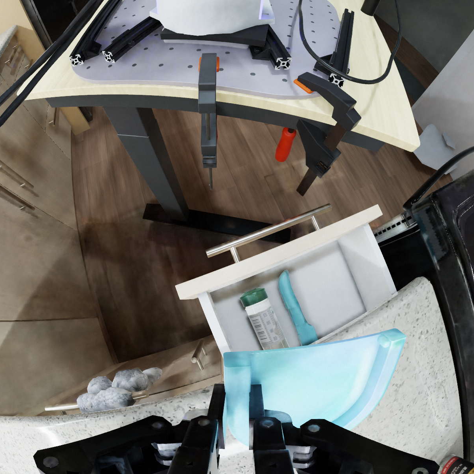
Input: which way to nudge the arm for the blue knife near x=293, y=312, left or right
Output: right
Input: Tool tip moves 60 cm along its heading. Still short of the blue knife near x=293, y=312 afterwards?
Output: no
